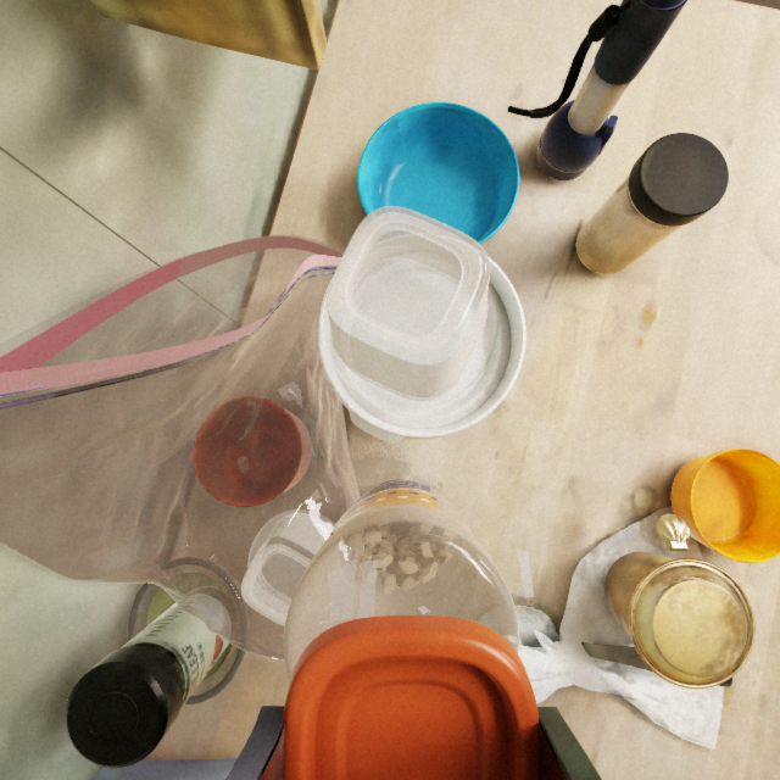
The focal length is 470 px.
### What's the grasp width for the gold metallic cup at (692, 638)? A rough figure will do. Answer in a sentence.
Width-wise, the gold metallic cup at (692, 638) comes in at 3 in.

### I'm about to grab the dark-capped container at (110, 735). How wide is it? A rough figure will do. Answer in a sentence.
To grasp the dark-capped container at (110, 735), the gripper must open about 2 in.

### How distant is the translucent plastic container at (438, 311) from the dark-capped container at (110, 735)? A rough figure will do. Answer in a sentence.
The distance separating the dark-capped container at (110, 735) and the translucent plastic container at (438, 311) is roughly 10 in.

